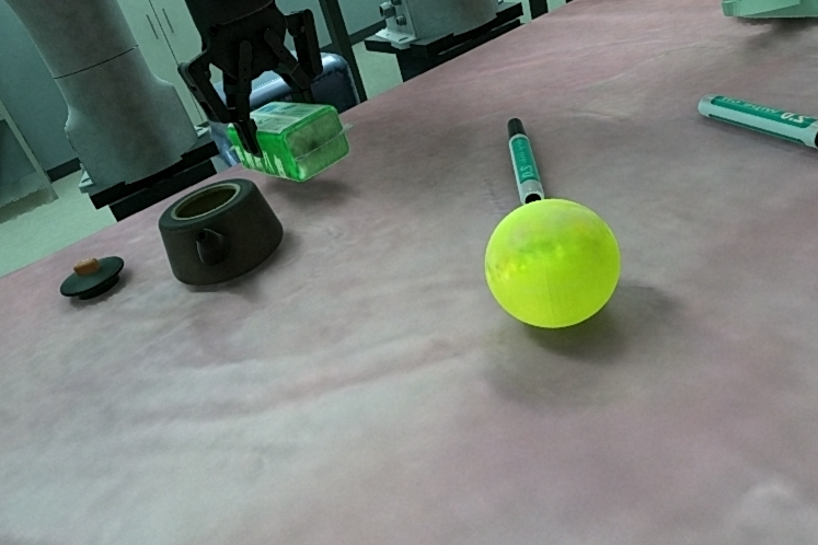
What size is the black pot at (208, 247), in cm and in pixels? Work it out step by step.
Real size ≈ 9.2 cm
Edges: (168, 258), (270, 207)
Size in pixels = √((270 - 168)² + (258 - 207)²) = 114 px
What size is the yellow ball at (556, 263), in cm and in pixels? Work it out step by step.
Real size ≈ 6.4 cm
Edges: (485, 263), (619, 263)
Size in pixels = 619 - 485 = 134 px
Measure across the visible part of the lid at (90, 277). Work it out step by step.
Real size ≈ 5.9 cm
Edges: (60, 288), (122, 267)
Size in pixels = √((122 - 60)² + (288 - 267)²) = 65 px
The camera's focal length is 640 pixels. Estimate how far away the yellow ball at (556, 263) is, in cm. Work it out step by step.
Depth = focal length · real size / size in pixels = 640 · 6.4 / 134 = 30.6 cm
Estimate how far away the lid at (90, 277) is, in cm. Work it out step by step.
Depth = focal length · real size / size in pixels = 640 · 5.9 / 65 = 58.1 cm
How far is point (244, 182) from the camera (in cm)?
52.9
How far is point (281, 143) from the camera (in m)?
0.558
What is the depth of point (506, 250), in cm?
31.5
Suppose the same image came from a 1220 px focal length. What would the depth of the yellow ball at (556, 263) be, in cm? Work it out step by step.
Depth = focal length · real size / size in pixels = 1220 · 6.4 / 134 = 58.3 cm
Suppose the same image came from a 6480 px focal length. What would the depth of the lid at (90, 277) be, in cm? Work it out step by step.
Depth = focal length · real size / size in pixels = 6480 · 5.9 / 65 = 588.2 cm
